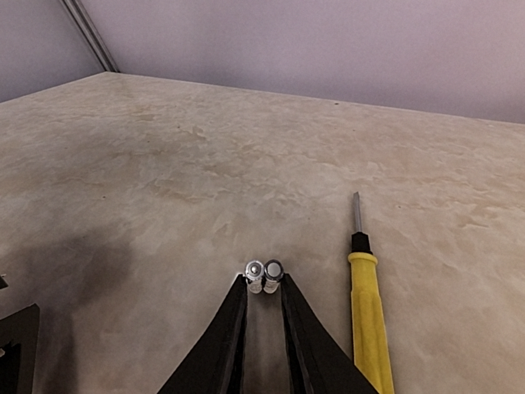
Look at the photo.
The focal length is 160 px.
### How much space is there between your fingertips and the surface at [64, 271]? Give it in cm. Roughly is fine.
16 cm

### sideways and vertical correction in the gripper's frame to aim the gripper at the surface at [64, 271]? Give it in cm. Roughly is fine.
Left: 16 cm, then down: 2 cm

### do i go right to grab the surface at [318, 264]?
Yep

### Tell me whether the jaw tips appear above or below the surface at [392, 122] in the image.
Below

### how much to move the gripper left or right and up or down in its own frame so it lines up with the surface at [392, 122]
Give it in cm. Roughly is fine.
Right: 23 cm, then up: 8 cm

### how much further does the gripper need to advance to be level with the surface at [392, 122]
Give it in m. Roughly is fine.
0.23 m

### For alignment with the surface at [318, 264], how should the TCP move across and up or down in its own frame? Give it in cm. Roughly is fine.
Right: 4 cm, then down: 2 cm

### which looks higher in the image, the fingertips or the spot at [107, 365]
The fingertips

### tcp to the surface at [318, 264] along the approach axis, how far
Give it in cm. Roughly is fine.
3 cm

